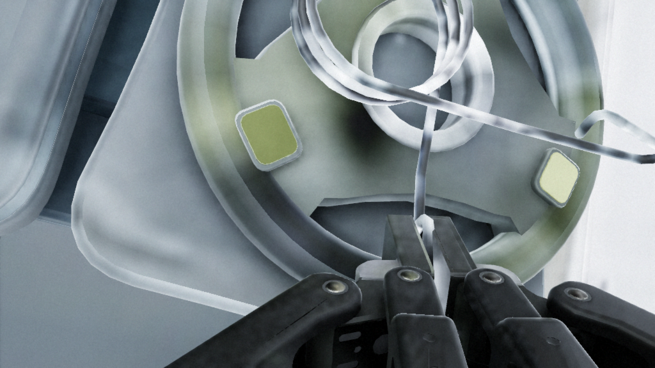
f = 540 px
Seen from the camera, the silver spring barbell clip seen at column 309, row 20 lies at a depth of 7 in.
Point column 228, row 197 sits 8 in from the camera.
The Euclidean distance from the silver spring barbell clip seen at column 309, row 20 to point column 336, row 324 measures 4 in.
